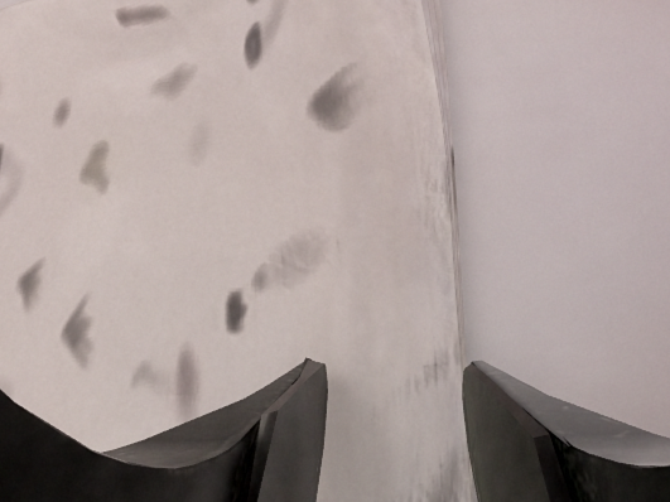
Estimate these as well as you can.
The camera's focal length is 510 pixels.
(1) What's the remaining forward stroke to the surface at x=333, y=280 in inches? Reply in plain English.
Solution: 1.0 inches.
(2) Is the surface at x=333, y=280 on the gripper's right or left side? Reply in plain English.
Solution: The surface at x=333, y=280? left.
(3) From the fingertips, how far forward (along the gripper axis) is the surface at x=376, y=322 in inches? Reply in plain English.
Solution: Still 0.6 inches.
